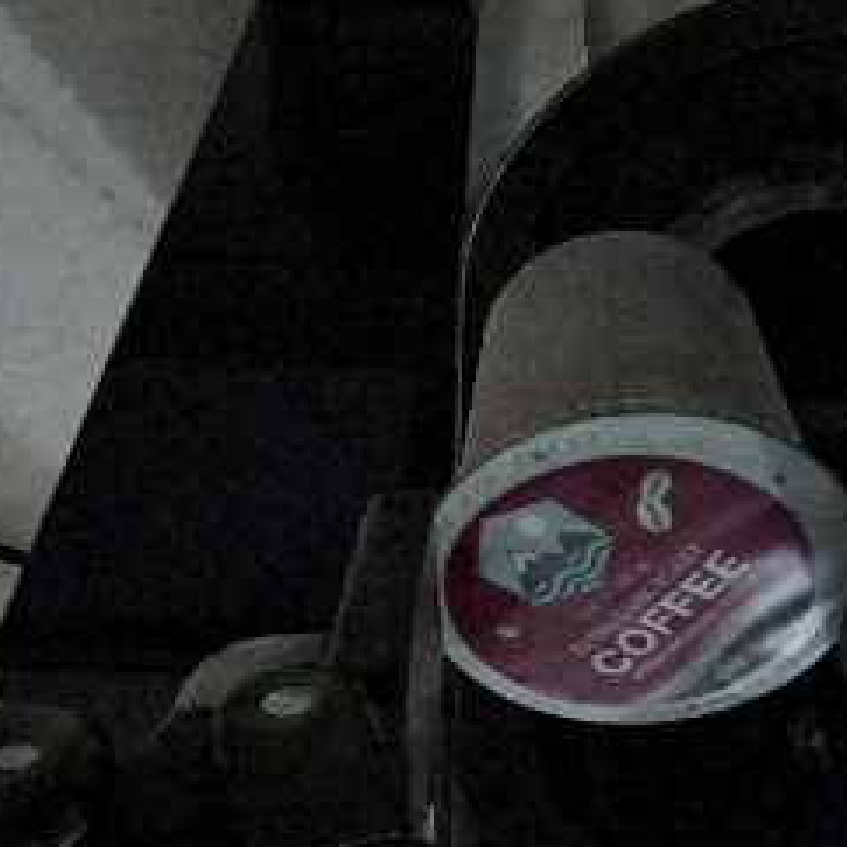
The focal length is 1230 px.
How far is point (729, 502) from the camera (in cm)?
12.6
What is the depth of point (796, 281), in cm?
24.8
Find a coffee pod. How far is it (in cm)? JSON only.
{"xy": [694, 568], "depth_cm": 13.2}
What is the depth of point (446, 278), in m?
0.31
